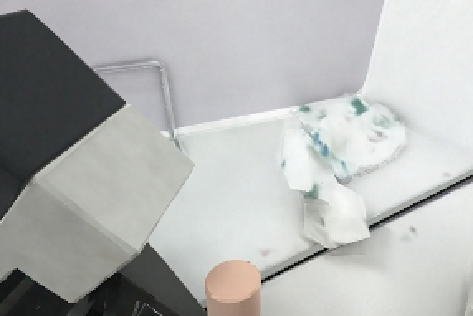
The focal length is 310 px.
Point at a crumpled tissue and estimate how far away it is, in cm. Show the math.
Location: (324, 217)
Endpoints: (304, 216), (363, 206)
Apparent size = √((363 - 304)² + (216 - 206)²) = 60 px
Real size ≈ 4.1 cm
Depth = focal length · real size / apparent size = 310 · 4.1 / 60 = 21.2 cm
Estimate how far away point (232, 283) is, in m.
0.072
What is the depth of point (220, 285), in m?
0.072
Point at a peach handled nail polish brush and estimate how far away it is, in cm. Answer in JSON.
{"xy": [238, 282], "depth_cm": 7.3}
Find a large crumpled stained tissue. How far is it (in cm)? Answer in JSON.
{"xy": [344, 153], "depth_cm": 28.0}
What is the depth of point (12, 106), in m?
0.049
